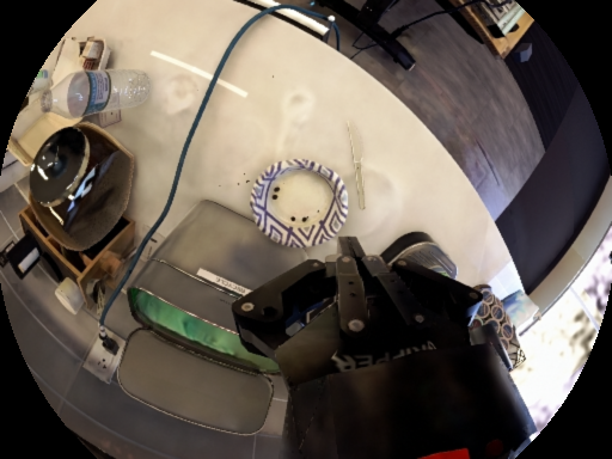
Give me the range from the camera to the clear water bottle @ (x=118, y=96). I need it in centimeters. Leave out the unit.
17.5
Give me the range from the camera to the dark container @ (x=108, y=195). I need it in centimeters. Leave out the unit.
25.4
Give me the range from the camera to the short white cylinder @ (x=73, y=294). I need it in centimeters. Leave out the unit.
21.5
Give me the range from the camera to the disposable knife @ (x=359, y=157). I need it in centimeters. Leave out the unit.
31.0
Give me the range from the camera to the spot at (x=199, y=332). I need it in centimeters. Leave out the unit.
27.9
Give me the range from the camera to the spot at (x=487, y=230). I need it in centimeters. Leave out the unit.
37.7
